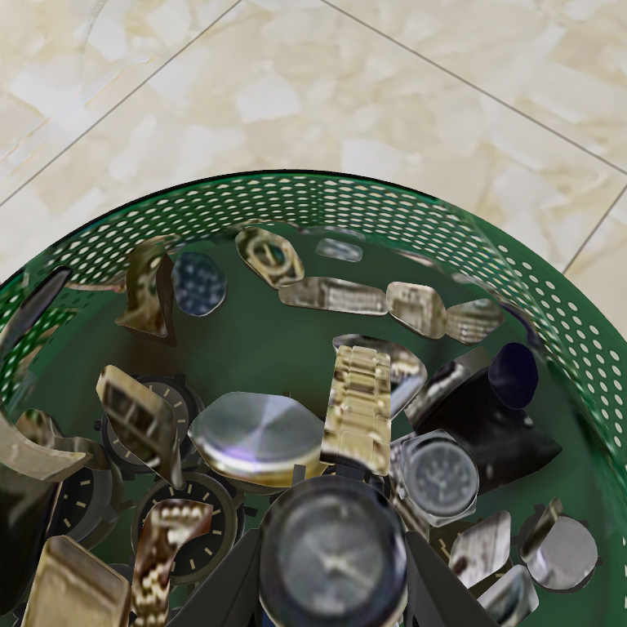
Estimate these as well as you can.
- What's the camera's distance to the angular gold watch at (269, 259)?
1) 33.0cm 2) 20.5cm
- 2
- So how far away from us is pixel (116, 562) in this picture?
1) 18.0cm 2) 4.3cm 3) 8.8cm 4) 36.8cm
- 1
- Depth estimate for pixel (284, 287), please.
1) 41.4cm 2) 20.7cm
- 2
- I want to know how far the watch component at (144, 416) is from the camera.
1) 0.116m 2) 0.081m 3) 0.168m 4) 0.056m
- 3
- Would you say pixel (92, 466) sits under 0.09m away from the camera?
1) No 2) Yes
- 1
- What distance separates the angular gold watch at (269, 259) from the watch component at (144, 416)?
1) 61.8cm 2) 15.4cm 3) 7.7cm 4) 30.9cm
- 3
